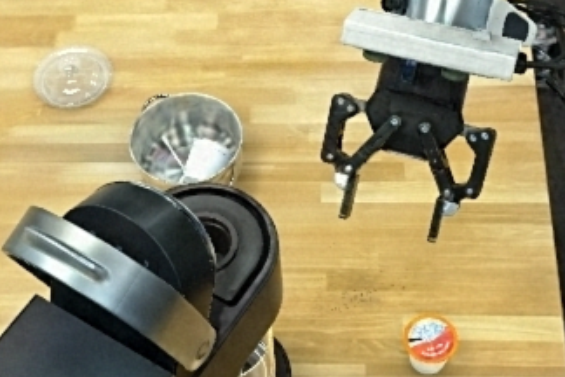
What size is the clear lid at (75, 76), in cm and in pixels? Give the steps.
Physical span ~ 9.3 cm
Edge pixels: (33, 76), (111, 76)
Span in pixels = 111 - 33 = 78 px
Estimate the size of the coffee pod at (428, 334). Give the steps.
Physical span ~ 5.3 cm
Edge pixels: (422, 316), (441, 368)
Span in pixels = sqrt((441 - 422)**2 + (368 - 316)**2) = 55 px
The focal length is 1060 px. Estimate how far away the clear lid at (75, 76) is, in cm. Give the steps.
Depth = focal length * physical span / span in pixels = 1060 * 9.3 / 78 = 126.4 cm
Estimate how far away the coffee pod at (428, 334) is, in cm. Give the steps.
Depth = focal length * physical span / span in pixels = 1060 * 5.3 / 55 = 102.1 cm
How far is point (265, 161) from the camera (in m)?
1.174
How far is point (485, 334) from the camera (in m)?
1.048
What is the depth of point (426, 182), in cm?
115.1
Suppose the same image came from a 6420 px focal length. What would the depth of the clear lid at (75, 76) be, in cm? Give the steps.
Depth = focal length * physical span / span in pixels = 6420 * 9.3 / 78 = 765.5 cm
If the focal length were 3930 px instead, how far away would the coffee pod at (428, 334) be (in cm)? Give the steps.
Depth = focal length * physical span / span in pixels = 3930 * 5.3 / 55 = 378.7 cm
